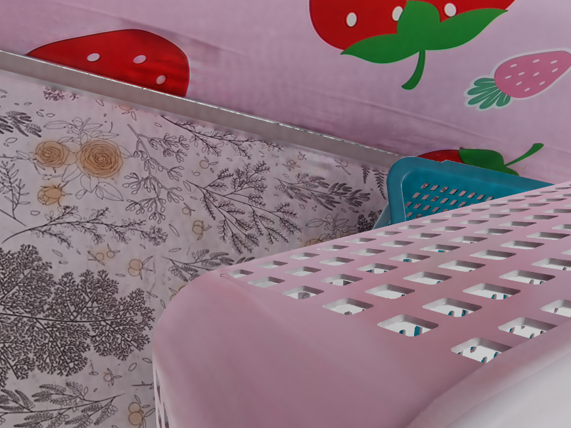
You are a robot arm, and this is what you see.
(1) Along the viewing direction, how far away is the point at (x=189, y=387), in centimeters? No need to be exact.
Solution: Maybe 10 centimeters.
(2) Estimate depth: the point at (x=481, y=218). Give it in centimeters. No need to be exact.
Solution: 16 centimeters from the camera.
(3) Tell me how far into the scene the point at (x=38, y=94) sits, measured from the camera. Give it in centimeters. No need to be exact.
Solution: 46 centimeters from the camera.
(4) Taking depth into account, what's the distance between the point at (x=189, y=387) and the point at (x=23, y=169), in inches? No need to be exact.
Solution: My estimate is 15 inches.
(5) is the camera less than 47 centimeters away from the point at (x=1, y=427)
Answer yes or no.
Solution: yes
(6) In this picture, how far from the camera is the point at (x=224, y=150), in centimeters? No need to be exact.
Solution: That's 51 centimeters.
